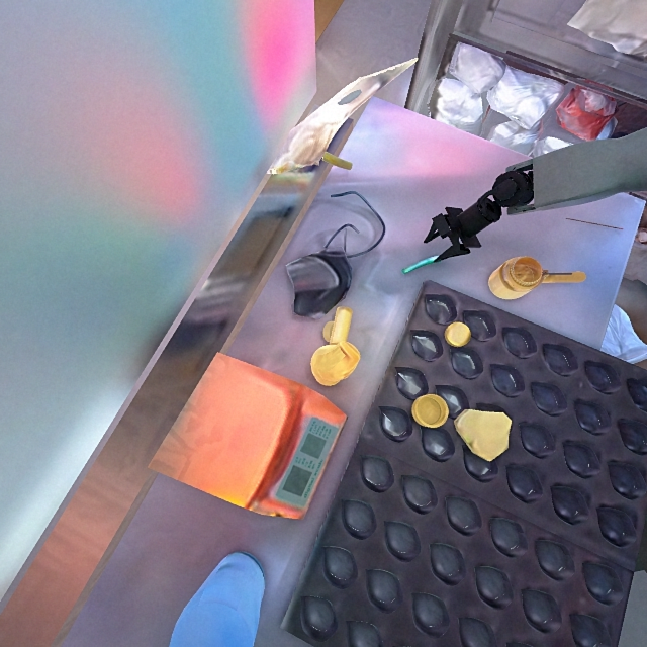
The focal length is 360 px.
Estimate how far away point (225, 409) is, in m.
0.736
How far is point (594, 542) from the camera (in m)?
0.739
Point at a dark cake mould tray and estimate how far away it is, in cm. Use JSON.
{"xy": [562, 492], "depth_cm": 78.1}
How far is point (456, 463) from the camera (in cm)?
78.0
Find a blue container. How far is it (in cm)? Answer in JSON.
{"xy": [213, 623], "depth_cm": 55.6}
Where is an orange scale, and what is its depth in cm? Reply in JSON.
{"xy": [222, 446], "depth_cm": 71.8}
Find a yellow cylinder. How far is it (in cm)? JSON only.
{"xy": [335, 337], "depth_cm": 82.9}
